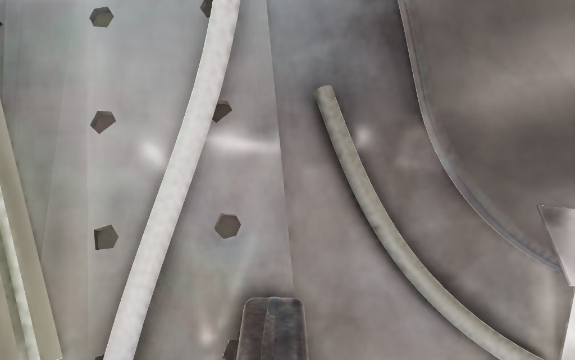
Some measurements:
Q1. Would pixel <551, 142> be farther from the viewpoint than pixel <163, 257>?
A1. Yes.

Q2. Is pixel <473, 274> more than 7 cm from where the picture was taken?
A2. Yes.

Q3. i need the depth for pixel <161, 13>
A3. 11.9 cm.

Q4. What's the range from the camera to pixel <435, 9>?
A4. 12.4 cm.

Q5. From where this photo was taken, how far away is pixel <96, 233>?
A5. 10.9 cm.

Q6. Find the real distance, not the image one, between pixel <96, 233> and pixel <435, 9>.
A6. 9.3 cm.

